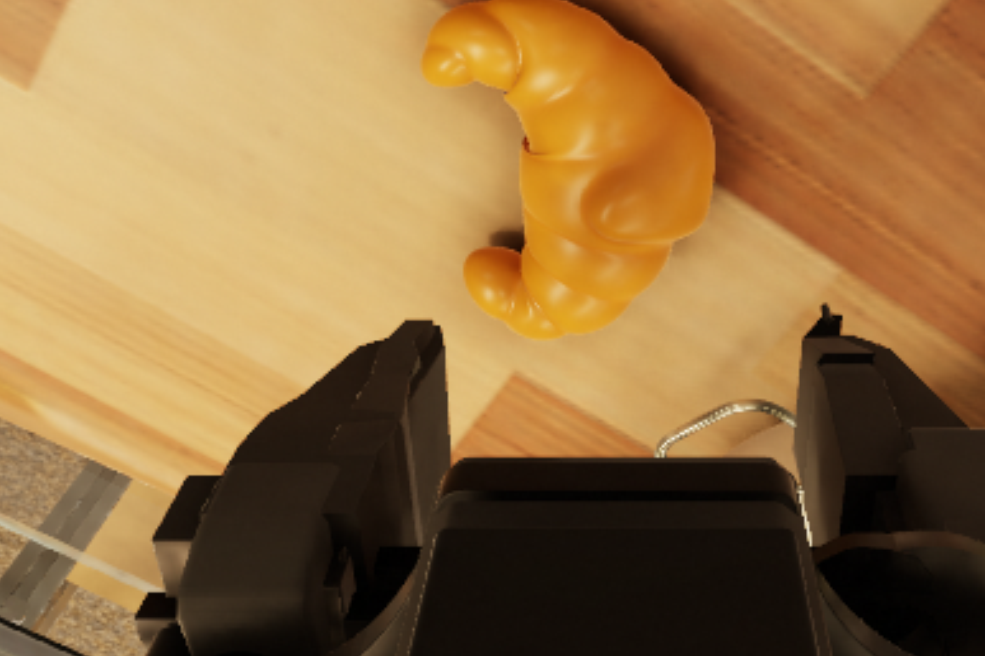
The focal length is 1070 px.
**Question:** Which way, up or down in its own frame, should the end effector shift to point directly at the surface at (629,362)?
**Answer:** Down

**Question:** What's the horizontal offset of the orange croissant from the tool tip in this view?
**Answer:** Left: 0.006 m

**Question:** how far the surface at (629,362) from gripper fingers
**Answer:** Approx. 0.071 m

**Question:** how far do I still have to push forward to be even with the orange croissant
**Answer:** Approx. 0.039 m

